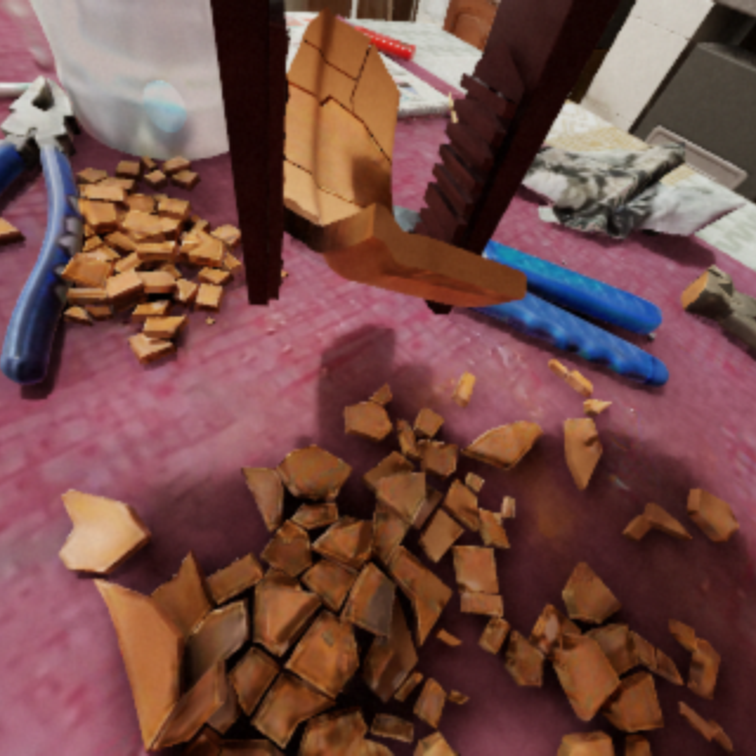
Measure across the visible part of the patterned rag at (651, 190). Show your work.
Actual size ~ 13.8 cm
Edge pixels: (534, 193), (720, 189)
Size in pixels = sqrt((720 - 534)**2 + (193 - 189)**2) = 186 px
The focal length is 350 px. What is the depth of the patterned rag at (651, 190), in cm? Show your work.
Distance = focal length * actual size / size in pixels = 350 * 13.8 / 186 = 26.0 cm
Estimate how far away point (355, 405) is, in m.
0.14
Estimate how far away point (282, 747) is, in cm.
8.2
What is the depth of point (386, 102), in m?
0.11
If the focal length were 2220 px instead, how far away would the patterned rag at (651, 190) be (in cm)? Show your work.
Distance = focal length * actual size / size in pixels = 2220 * 13.8 / 186 = 164.7 cm
